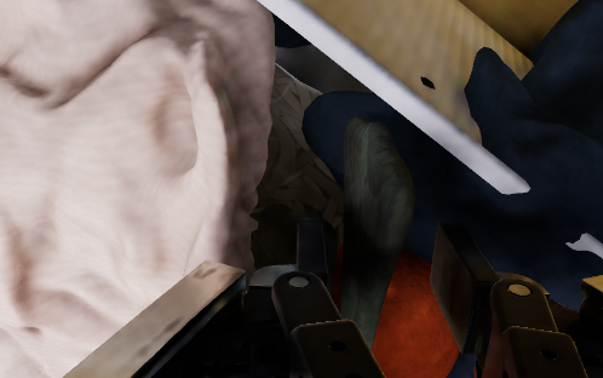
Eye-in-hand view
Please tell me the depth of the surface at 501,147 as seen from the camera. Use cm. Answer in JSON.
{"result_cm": 16.4}
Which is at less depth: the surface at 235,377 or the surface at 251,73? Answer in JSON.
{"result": "surface at 235,377"}
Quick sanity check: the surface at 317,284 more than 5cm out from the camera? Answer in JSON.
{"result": true}
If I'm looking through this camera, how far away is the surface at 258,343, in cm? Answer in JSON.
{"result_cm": 12.0}
